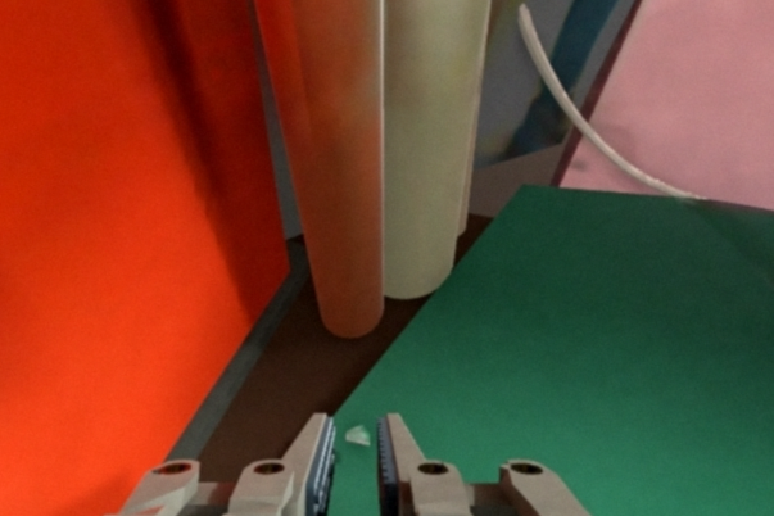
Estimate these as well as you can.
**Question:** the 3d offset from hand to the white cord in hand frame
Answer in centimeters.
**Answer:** right 11; up 19; forward 11

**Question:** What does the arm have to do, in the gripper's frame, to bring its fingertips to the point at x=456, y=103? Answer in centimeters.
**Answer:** right 4; up 13; forward 2

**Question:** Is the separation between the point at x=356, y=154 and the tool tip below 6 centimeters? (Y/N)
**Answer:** N

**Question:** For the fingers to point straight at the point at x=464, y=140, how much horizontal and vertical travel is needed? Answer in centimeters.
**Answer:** right 5; up 12

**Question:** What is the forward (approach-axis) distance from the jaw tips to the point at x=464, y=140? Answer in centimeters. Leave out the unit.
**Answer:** 5

